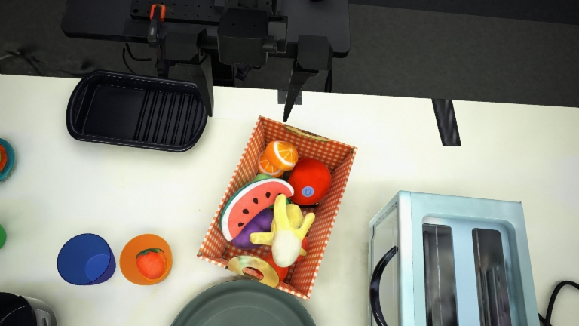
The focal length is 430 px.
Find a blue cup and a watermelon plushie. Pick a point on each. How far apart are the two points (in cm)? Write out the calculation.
Blue cup: pixel (95, 256), depth ~ 73.1 cm
Watermelon plushie: pixel (231, 227), depth ~ 66.7 cm
Offset in the image plane ~ 24.4 cm
Depth offset = 73.1 - 66.7 = 6.4 cm
Distance = sqrt(offset in the image plane**2 + depth offset**2) = sqrt(24.4**2 + 6.4**2) = 25.2 cm
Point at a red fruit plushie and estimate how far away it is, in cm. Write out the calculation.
Location: (315, 184)
Opposite edges: (295, 165), (321, 199)
Span in the image = sqrt((321 - 295)**2 + (199 - 165)**2) = 43 px
Actual span ~ 7.5 cm
Distance from the camera = focal length * actual span / span in the image = 430 * 7.5 / 43 = 75.0 cm
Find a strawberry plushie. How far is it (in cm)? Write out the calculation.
Location: (152, 257)
Opposite edges: (150, 248), (153, 279)
Span in the image = sqrt((153 - 150)**2 + (279 - 248)**2) = 31 px
Actual span ~ 4.9 cm
Distance from the camera = focal length * actual span / span in the image = 430 * 4.9 / 31 = 68.0 cm
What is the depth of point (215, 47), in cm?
47.9
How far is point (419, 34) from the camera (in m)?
1.998
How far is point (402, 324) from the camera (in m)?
0.541
